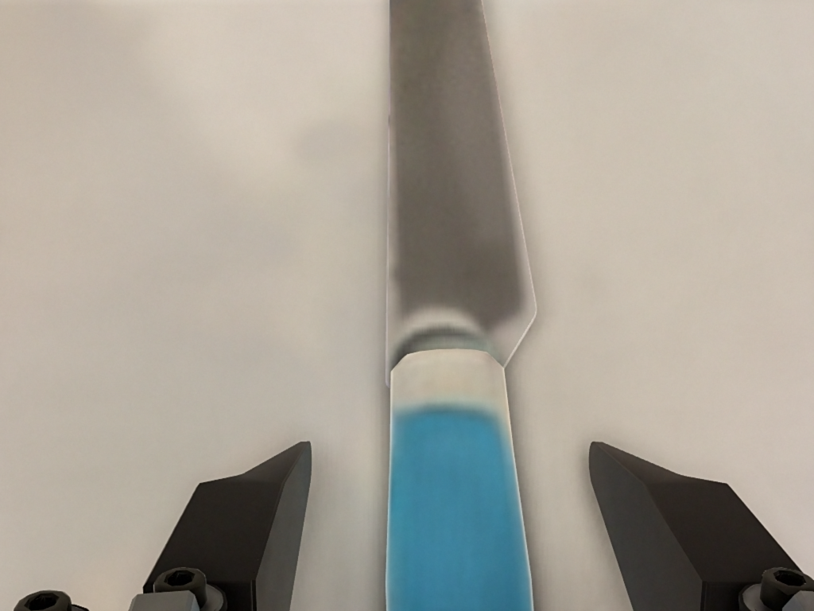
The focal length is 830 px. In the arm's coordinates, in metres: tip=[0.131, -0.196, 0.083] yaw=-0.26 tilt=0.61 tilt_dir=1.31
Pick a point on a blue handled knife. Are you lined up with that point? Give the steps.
Blue handled knife: at (482, 271)
Where the gripper would land, going straight down: (449, 465)
Gap right in the image ≈ 0.009 m
Gap up in the image ≈ 0.046 m
Image right, in the arm's axes = (cos(yaw), sin(yaw)) = (cos(-0.26), sin(-0.26)) = (0.966, -0.257)
Image up, in the arm's axes = (-sin(yaw), cos(yaw)) = (0.257, 0.966)
Move = gap right × image right + gap up × image up = 0.009 × (0.966, -0.257) + 0.046 × (0.257, 0.966) = (0.021, 0.042) m
Target = tip + move = (0.131, -0.196) + (0.021, 0.042) = (0.152, -0.154) m
Distance to move = √(0.021² + 0.042²) = 0.047 m
Lined up (within 0.02 m)? 0.047 ≥ 0.02, so no
